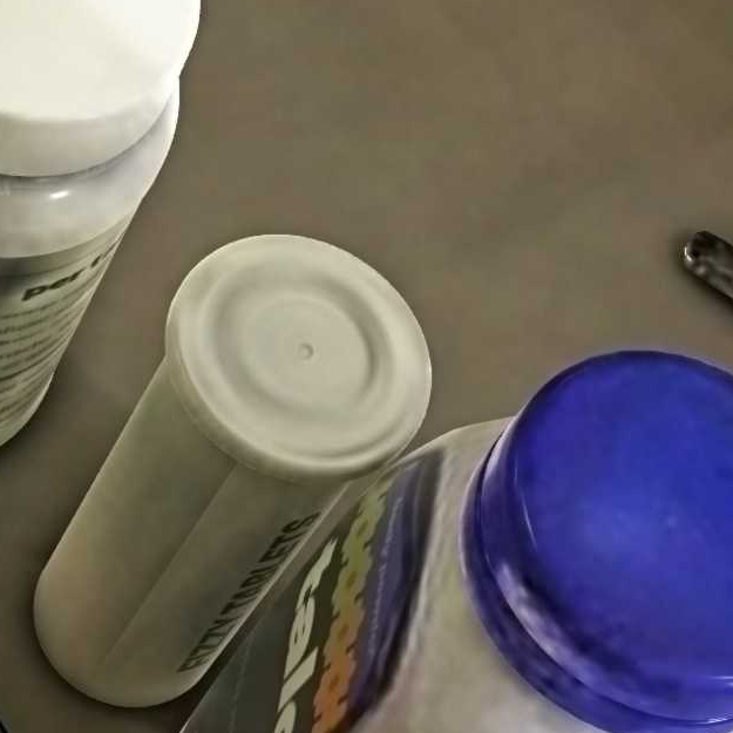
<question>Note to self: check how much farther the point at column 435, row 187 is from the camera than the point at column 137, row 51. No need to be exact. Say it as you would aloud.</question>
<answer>Five inches</answer>
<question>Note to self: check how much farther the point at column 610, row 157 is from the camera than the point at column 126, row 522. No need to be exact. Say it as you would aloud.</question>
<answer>Five inches</answer>
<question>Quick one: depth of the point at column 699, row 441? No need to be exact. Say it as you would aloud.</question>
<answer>Eleven inches</answer>
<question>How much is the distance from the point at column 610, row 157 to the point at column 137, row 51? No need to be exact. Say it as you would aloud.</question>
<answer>Six inches</answer>
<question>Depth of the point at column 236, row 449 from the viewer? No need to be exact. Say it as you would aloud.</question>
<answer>Thirteen inches</answer>
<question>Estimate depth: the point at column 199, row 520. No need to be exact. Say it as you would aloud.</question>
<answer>Thirteen inches</answer>
